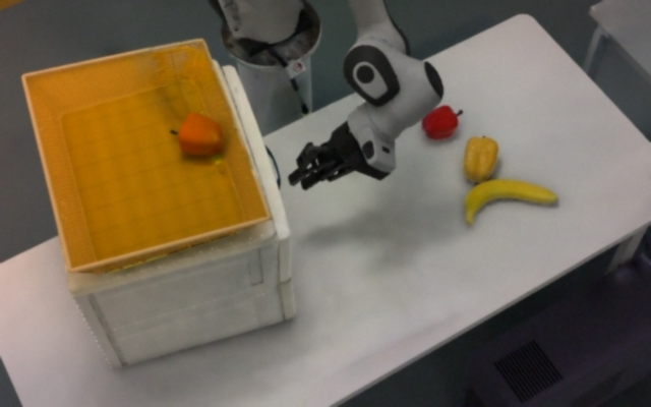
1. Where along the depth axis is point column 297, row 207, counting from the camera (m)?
Around 2.02 m
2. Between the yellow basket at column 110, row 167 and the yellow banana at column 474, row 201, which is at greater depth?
The yellow banana
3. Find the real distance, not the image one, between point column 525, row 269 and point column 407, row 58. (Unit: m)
Around 0.53 m
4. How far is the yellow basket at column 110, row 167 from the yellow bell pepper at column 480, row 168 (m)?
Around 0.77 m
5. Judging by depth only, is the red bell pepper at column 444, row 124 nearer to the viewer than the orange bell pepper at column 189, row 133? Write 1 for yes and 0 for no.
0
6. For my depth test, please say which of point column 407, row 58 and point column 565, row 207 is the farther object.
Point column 565, row 207
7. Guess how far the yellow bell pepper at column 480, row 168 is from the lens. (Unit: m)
Around 2.00 m
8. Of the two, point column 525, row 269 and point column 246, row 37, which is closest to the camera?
Point column 525, row 269
